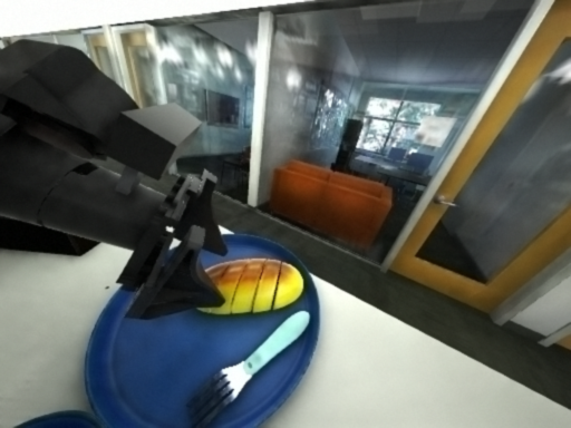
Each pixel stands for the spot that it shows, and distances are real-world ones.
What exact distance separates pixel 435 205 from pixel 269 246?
1829 millimetres

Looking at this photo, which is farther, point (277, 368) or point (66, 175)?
point (277, 368)

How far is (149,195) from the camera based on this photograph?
0.484 feet

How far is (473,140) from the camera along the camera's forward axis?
4.194 feet

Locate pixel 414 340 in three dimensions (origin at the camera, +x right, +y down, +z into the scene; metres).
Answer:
(0.169, 0.166, 0.224)

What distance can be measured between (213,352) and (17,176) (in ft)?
0.662

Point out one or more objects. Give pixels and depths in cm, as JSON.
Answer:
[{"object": "utensil", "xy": [238, 371], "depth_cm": 15.9}]

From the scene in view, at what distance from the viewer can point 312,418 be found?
0.150 m

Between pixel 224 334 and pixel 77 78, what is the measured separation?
0.258 metres

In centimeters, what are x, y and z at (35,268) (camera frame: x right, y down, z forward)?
(-33.5, 7.2, 22.8)

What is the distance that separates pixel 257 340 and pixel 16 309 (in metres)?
0.263

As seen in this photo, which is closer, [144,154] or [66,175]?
[144,154]

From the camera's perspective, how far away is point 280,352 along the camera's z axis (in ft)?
0.608

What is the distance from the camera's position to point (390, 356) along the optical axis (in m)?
0.203

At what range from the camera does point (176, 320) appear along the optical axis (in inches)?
7.74

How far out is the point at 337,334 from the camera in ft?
0.705

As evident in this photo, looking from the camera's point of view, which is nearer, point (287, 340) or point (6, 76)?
point (6, 76)

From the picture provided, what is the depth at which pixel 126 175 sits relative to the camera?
5.00 inches
